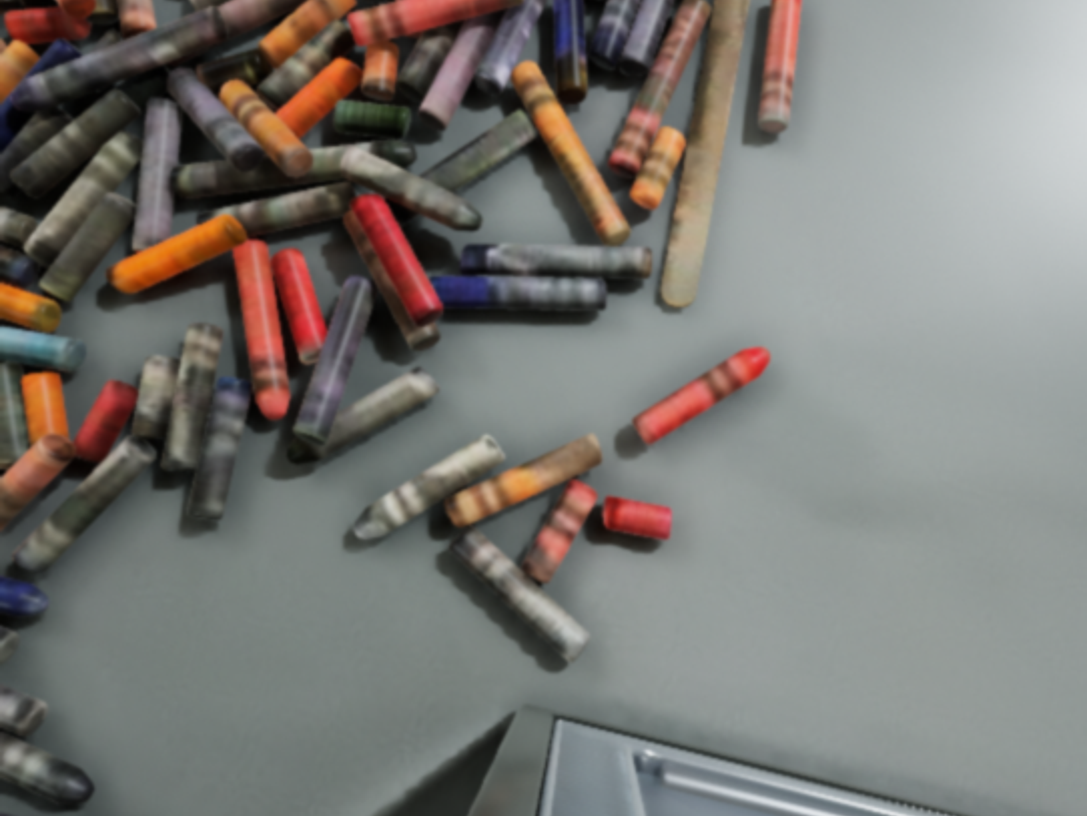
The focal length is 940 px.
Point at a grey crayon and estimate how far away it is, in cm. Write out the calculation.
Pixel: (159, 381)
Edge pixels: (148, 437), (163, 357)
Size in pixels = √((163 - 148)² + (437 - 357)²) = 81 px
Physical size ≈ 2.0 cm
Distance = focal length × physical size / size in pixels = 940 × 2.0 / 81 = 23.2 cm
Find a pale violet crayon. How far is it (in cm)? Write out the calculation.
Pixel: (147, 213)
Edge pixels: (150, 246), (166, 98)
Size in pixels = √((166 - 150)² + (246 - 98)²) = 149 px
Physical size ≈ 3.9 cm
Distance = focal length × physical size / size in pixels = 940 × 3.9 / 149 = 24.6 cm
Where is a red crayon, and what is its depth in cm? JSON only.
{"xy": [301, 315], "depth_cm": 23.0}
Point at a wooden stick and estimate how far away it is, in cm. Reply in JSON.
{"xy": [718, 65], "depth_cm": 25.1}
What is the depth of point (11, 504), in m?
0.22
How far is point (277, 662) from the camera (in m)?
0.23
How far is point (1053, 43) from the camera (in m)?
0.26
